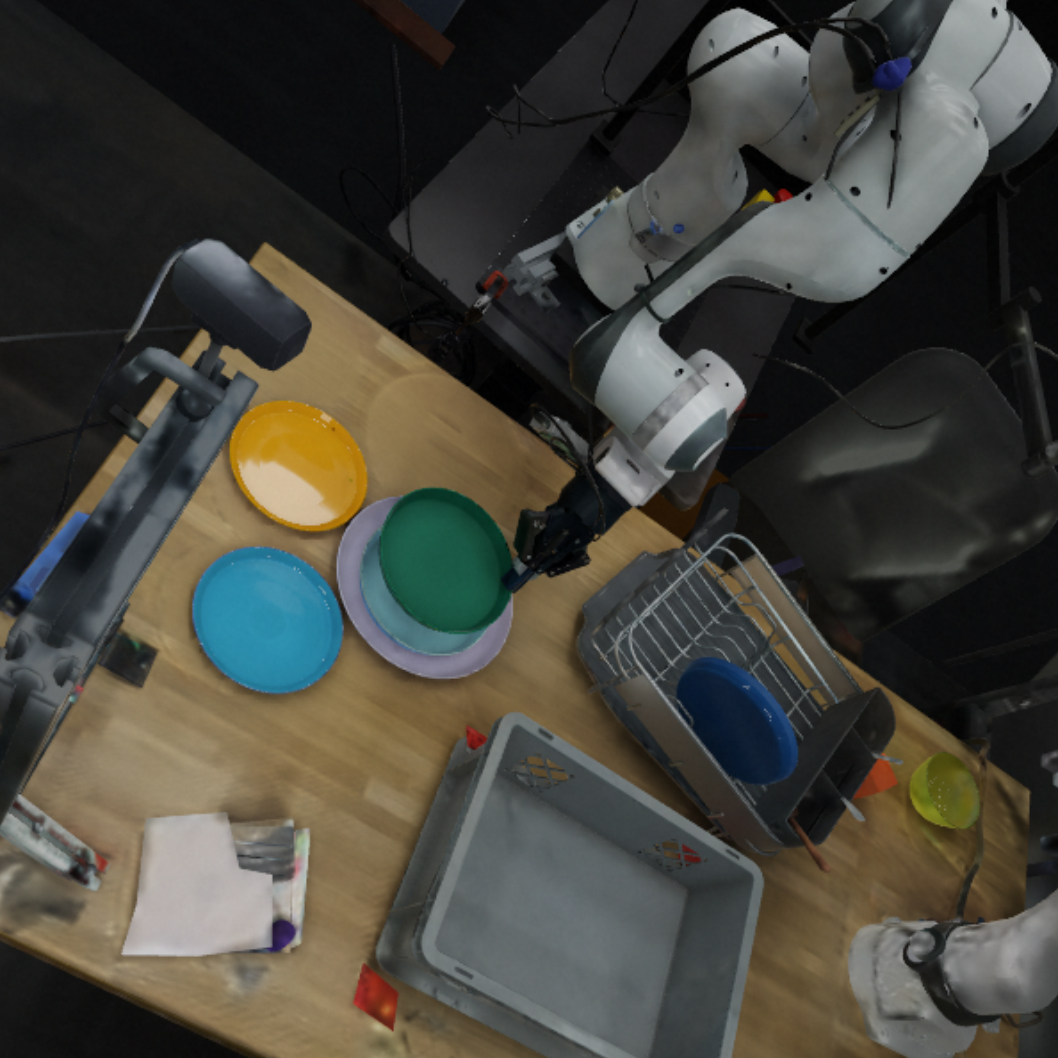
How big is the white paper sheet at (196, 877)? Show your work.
Actual size ≈ 13.8 cm
Endpoints: (196, 814), (196, 956)
Size in the image = 956 - 814 = 142 px
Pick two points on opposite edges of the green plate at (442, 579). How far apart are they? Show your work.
Actual size ≈ 17.9 cm
Endpoints: (446, 488), (446, 632)
Size in the image = 632 - 488 = 144 px
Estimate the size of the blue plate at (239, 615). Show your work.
Actual size ≈ 17.7 cm
Endpoints: (211, 564), (324, 676)
Size in the image = √((324 - 211)² + (676 - 564)²) = 159 px
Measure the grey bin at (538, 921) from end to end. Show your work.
Actual size ≈ 41.1 cm
Endpoints: (422, 826), (742, 994)
Size in the image = √((742 - 422)² + (994 - 826)²) = 361 px
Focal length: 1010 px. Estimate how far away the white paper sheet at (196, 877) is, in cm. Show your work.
Depth = focal length × actual size / size in the image = 1010 × 13.8 / 142 = 98.2 cm
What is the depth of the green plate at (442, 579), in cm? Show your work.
Depth = focal length × actual size / size in the image = 1010 × 17.9 / 144 = 125.5 cm
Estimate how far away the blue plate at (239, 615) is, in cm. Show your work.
Depth = focal length × actual size / size in the image = 1010 × 17.7 / 159 = 112.4 cm
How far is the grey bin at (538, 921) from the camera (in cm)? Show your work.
Depth = focal length × actual size / size in the image = 1010 × 41.1 / 361 = 115.0 cm
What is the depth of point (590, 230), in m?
1.43
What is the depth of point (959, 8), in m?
0.85
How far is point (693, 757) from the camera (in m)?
1.27
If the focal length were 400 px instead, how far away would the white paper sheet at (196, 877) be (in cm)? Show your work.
Depth = focal length × actual size / size in the image = 400 × 13.8 / 142 = 38.9 cm
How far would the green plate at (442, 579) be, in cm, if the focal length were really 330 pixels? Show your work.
Depth = focal length × actual size / size in the image = 330 × 17.9 / 144 = 41.0 cm
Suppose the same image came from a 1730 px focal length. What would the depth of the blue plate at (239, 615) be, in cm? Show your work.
Depth = focal length × actual size / size in the image = 1730 × 17.7 / 159 = 192.6 cm
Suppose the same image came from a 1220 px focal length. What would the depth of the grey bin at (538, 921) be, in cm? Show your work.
Depth = focal length × actual size / size in the image = 1220 × 41.1 / 361 = 138.9 cm
